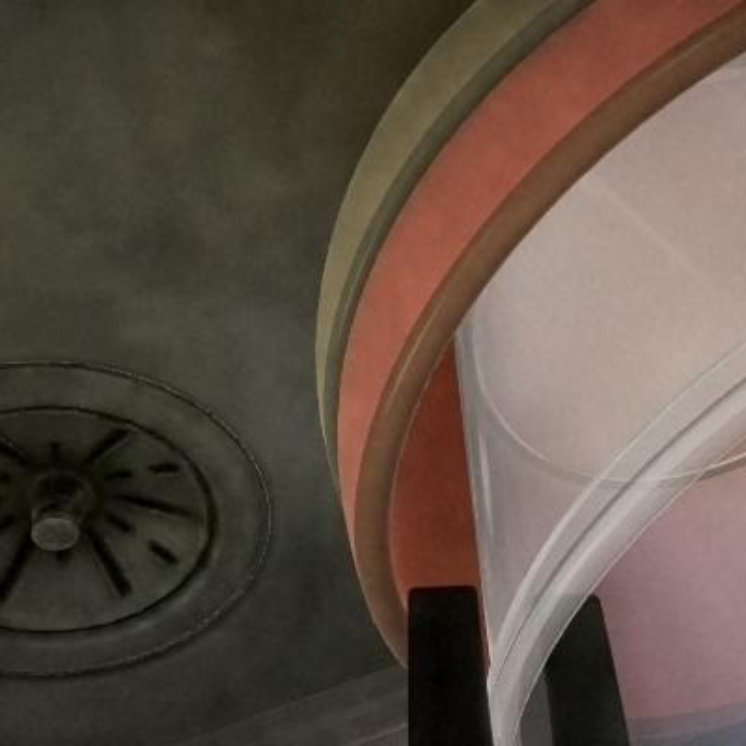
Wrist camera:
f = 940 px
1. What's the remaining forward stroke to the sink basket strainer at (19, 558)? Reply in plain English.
Something like 12.2 centimeters.
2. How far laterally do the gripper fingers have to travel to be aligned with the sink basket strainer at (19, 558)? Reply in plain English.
My estimate is 12.1 centimeters to the left.
